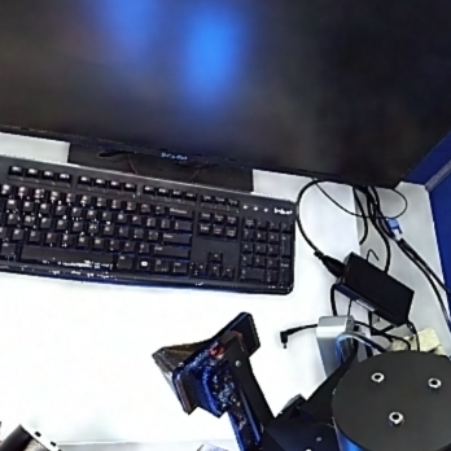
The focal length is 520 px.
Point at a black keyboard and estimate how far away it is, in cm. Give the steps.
Pixel: (222, 228)
Endpoints: (115, 284), (131, 172)
Size in pixels = sqrt((131 - 115)^2 + (284 - 172)^2) = 113 px
Physical size ≈ 15.8 cm
Depth = focal length * physical size / size in pixels = 520 * 15.8 / 113 = 72.7 cm
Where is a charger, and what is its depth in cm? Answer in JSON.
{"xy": [384, 300], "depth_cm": 78.6}
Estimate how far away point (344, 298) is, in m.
0.791
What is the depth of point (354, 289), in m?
0.767
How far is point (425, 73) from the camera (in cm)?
51.7
